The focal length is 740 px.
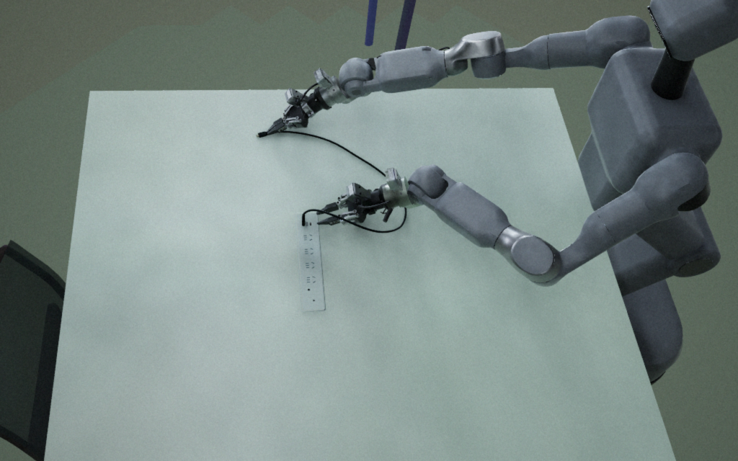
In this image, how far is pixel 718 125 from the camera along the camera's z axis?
5.299 feet

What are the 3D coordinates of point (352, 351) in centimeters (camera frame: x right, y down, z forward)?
(-3.9, 29.0, 176.7)

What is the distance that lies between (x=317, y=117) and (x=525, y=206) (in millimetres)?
652

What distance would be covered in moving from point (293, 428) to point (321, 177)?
70.8 cm

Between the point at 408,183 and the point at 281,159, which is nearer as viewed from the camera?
the point at 408,183

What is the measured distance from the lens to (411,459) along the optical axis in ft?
5.372

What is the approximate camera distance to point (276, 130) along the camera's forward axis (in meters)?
2.090

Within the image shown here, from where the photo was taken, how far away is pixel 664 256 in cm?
220.4

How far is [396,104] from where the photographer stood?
2.212 metres

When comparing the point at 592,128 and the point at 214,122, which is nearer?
the point at 592,128

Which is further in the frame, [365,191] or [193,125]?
[193,125]

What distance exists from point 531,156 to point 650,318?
0.740 m

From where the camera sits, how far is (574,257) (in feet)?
5.387

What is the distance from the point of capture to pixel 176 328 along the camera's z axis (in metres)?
1.759

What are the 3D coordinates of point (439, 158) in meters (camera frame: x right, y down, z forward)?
(0.204, -0.208, 2.113)

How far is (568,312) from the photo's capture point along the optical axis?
1873 millimetres

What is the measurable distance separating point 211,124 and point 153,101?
0.191m
